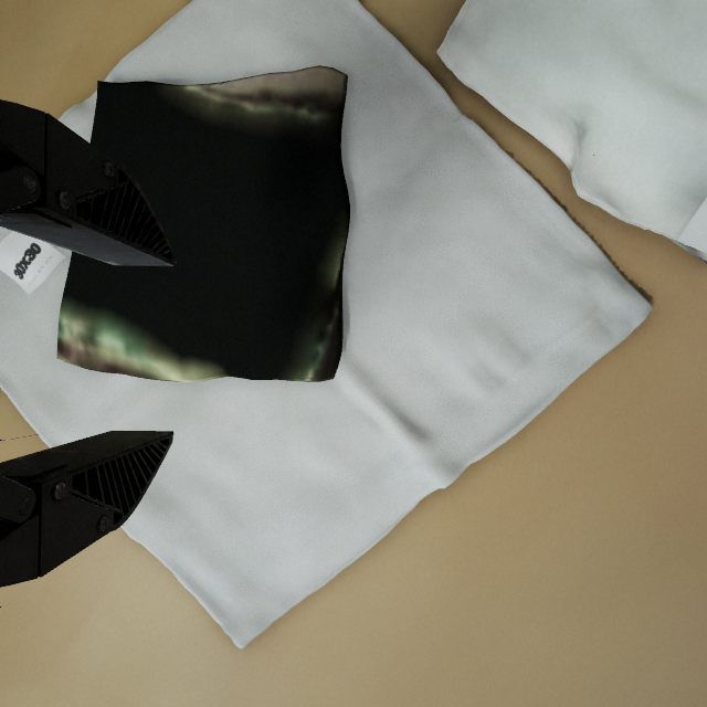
The distance from the camera to the point at (571, 235) comes out to 25 centimetres.
In this image, the depth of the point at (587, 90) is roughly 24 centimetres.
Measured from the camera, the point at (572, 59) is 24 centimetres away.
In this image, the depth of the point at (354, 447) is roughly 25 centimetres.
In this image, the depth of the point at (130, 141) is roughly 25 centimetres.
Relative to the camera, the point at (186, 23) sits at a depth of 26 centimetres.
The depth at the point at (337, 336) is 24 centimetres.
